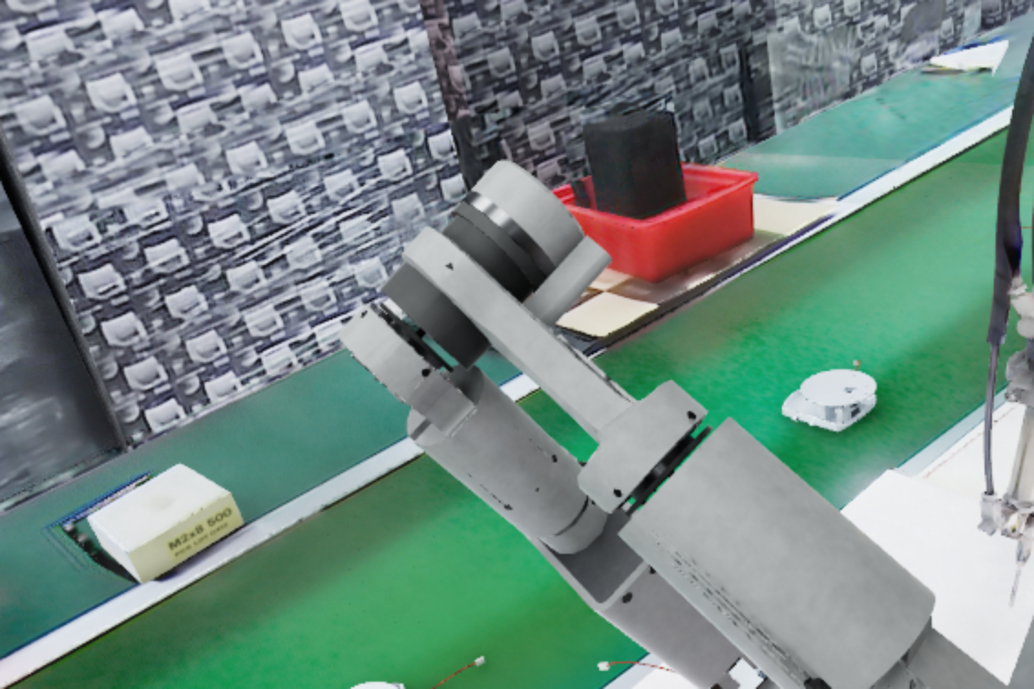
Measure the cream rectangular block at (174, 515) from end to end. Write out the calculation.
Physical span ≈ 13.9 cm
Edge pixels: (110, 553), (223, 488)
Apparent span = sqrt((223 - 110)^2 + (553 - 488)^2) = 130 px
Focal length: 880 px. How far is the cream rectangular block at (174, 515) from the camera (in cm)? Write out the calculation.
Distance = focal length * physical span / apparent span = 880 * 13.9 / 130 = 94.1 cm
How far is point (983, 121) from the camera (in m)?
1.469
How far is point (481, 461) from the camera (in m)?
0.348
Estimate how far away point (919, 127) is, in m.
1.531
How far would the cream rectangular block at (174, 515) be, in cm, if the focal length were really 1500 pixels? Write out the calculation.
Distance = focal length * physical span / apparent span = 1500 * 13.9 / 130 = 160.4 cm
